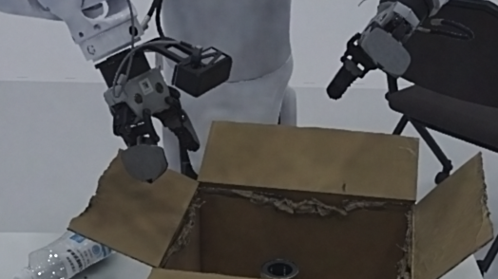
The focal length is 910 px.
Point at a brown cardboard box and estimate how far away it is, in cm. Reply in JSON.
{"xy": [265, 178], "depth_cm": 125.2}
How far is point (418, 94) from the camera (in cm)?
276.5
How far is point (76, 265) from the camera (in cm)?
131.3
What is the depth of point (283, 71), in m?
1.545
